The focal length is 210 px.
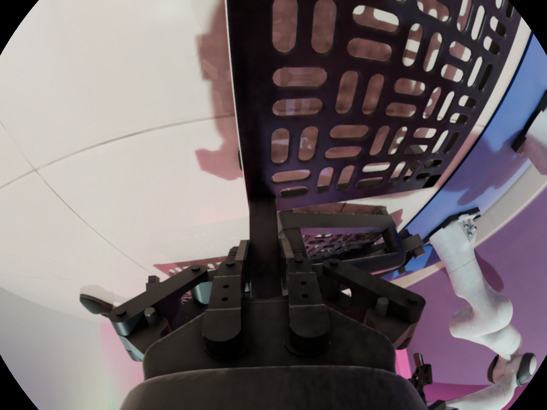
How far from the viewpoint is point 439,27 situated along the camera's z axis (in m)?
0.065

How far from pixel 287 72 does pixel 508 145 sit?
20.32 inches

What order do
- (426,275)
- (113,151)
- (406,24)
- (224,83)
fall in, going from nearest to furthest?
(406,24)
(224,83)
(113,151)
(426,275)

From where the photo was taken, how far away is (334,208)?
0.325 m

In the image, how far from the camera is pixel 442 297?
2.991 feet

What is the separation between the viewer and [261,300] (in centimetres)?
8.4

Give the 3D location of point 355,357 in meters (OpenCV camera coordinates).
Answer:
(0.024, 0.045, 0.049)

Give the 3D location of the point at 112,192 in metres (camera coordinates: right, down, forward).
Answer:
(-0.190, -0.014, 0.204)

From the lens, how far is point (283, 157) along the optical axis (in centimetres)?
21.7

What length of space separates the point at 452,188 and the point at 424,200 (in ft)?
0.253

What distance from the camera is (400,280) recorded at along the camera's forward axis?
1332mm

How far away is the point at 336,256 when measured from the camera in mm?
370

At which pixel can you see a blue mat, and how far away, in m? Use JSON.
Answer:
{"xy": [483, 181], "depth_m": 0.364}

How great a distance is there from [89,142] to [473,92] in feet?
1.106

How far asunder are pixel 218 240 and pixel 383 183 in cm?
26.4

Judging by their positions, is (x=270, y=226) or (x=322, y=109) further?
(x=270, y=226)

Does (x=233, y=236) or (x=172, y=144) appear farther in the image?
(x=233, y=236)

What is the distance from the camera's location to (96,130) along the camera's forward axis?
0.138 meters
